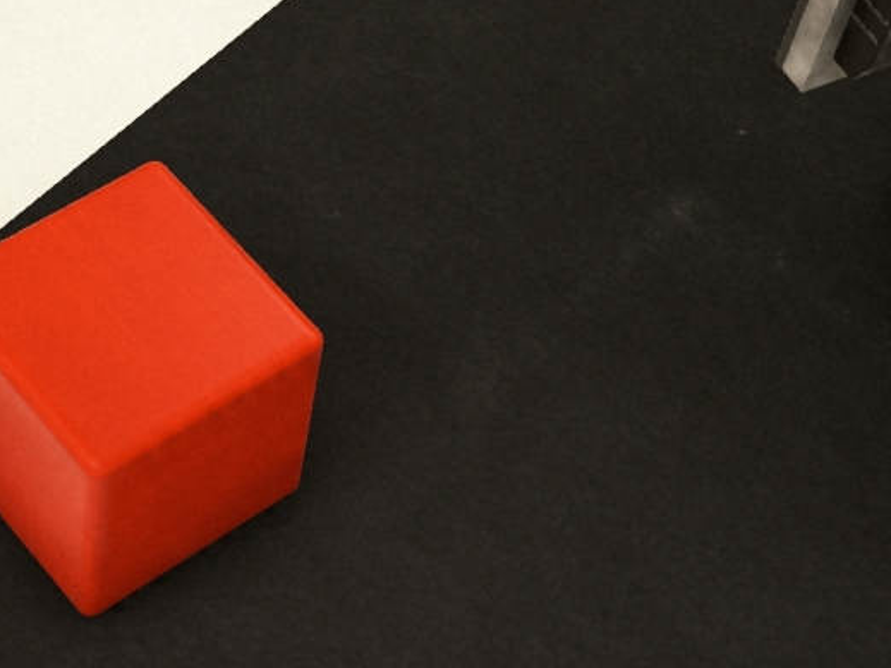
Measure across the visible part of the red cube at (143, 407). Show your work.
True size ≈ 6.6 cm
Opposite edges: (29, 226), (223, 535)
Size in the image = √((223 − 29)² + (535 − 226)²) = 365 px
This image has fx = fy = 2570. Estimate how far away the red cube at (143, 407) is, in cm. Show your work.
Distance from the camera = focal length × true size ÷ size in the image = 2570 × 6.6 ÷ 365 = 46.5 cm
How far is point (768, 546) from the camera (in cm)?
48.0
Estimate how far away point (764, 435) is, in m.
0.495
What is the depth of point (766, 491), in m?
0.487
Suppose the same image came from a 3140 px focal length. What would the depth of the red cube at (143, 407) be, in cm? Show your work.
Distance from the camera = focal length × true size ÷ size in the image = 3140 × 6.6 ÷ 365 = 56.8 cm
